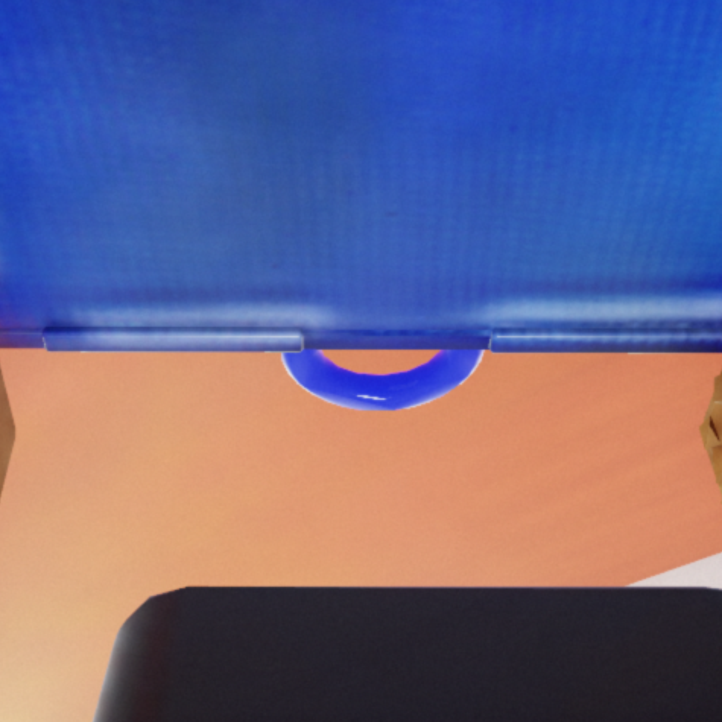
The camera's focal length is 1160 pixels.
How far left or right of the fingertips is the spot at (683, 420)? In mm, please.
55 millimeters to the right.
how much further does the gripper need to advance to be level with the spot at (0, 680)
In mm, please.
56 millimeters.
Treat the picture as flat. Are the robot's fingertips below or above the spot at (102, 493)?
The robot's fingertips appear above the spot at (102, 493) in the picture.
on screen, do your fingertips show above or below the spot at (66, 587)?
In the photo, the fingertips are above the spot at (66, 587).
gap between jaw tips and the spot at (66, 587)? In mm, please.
Around 130 millimeters to the spot at (66, 587).
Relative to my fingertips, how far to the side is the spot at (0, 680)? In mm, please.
73 millimeters to the left, approximately.
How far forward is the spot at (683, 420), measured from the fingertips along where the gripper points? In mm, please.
Approx. 45 millimeters.
